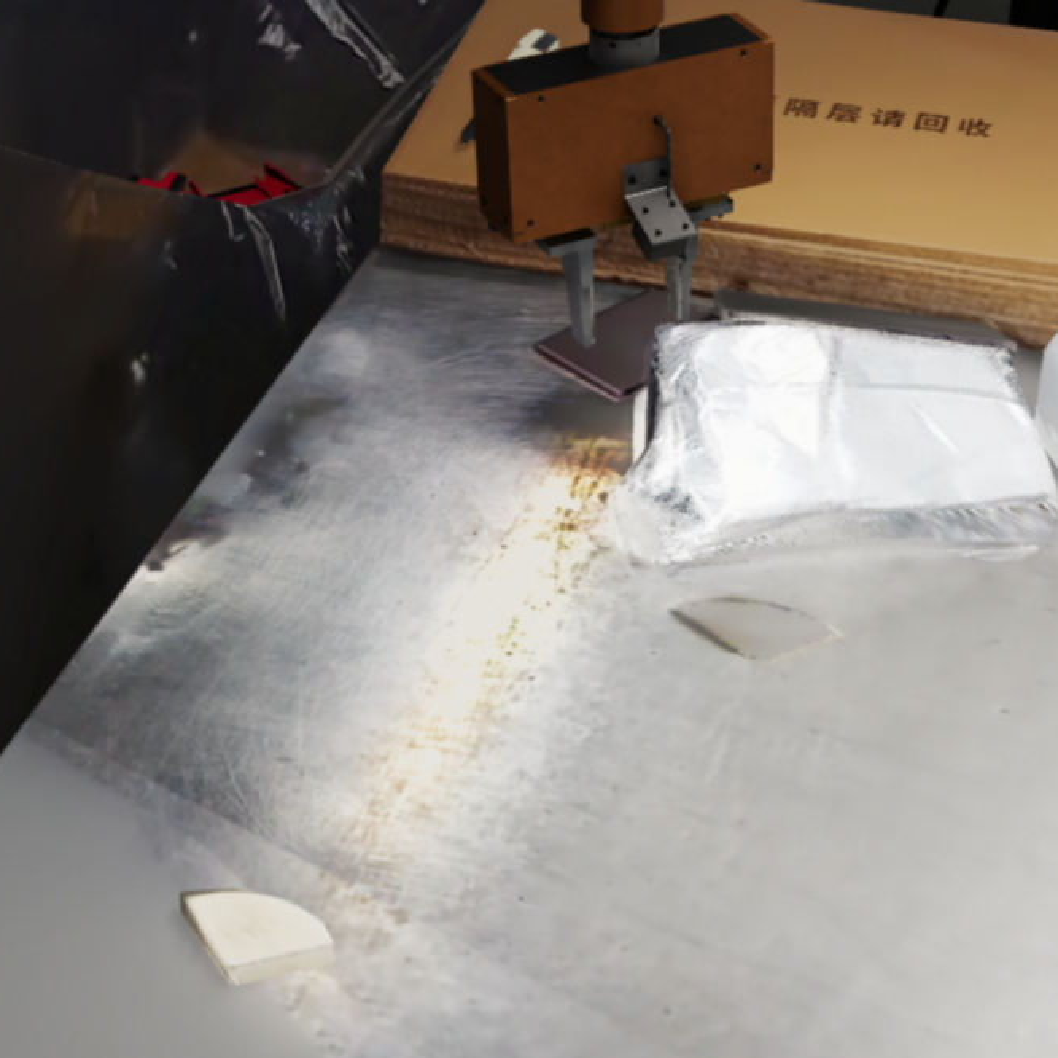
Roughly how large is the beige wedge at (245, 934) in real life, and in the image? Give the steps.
Real size ≈ 5.7 cm
Edge pixels: (199, 938), (327, 929)
Apparent size = √((327 − 199)² + (938 − 929)²) = 128 px
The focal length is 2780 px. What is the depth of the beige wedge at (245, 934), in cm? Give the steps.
Distance from the camera = focal length × real size / apparent size = 2780 × 5.7 / 128 = 123.8 cm
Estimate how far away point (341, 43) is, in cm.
228.2
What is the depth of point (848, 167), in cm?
174.0
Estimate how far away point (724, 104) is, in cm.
146.6
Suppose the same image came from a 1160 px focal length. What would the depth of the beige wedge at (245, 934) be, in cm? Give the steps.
Distance from the camera = focal length × real size / apparent size = 1160 × 5.7 / 128 = 51.7 cm
